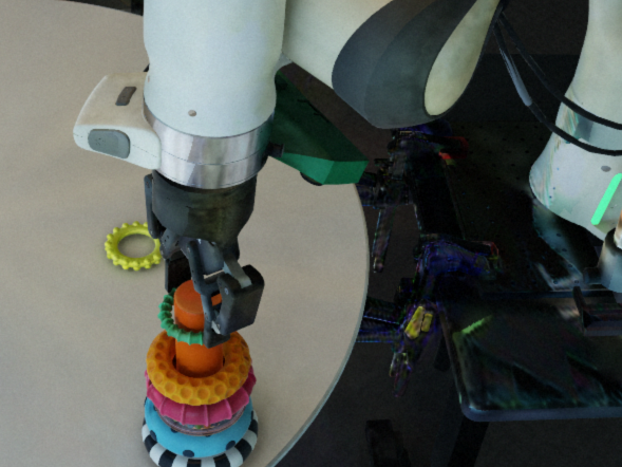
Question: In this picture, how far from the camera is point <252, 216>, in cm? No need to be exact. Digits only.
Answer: 119

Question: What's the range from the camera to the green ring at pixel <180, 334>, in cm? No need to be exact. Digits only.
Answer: 84

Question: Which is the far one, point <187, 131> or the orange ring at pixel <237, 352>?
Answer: orange ring at pixel <237, 352>

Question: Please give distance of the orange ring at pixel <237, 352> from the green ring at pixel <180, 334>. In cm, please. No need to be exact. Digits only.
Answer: 7

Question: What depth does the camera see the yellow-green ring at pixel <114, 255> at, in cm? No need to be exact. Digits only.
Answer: 111

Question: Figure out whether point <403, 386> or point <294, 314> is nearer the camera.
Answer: point <294, 314>

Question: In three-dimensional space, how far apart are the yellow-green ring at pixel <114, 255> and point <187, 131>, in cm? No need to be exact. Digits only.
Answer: 47

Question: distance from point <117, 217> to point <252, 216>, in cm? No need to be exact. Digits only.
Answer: 15

